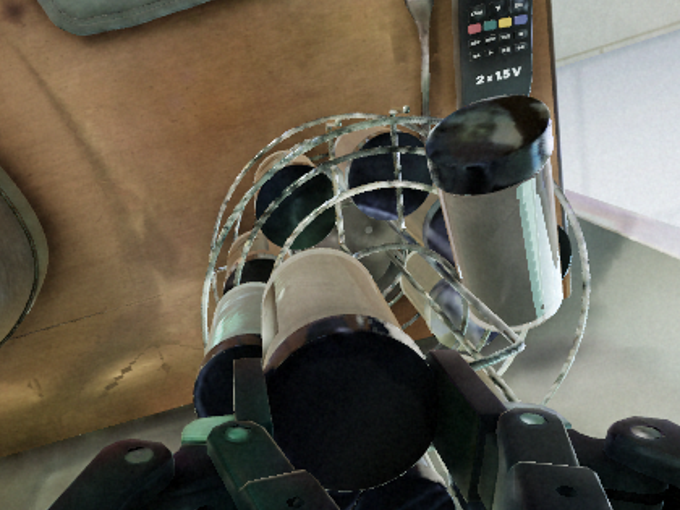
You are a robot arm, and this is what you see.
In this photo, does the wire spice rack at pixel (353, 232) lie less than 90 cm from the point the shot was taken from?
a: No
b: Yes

b

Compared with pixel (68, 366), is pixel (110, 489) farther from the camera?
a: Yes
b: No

b

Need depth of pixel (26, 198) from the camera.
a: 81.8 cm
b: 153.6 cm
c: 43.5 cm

c

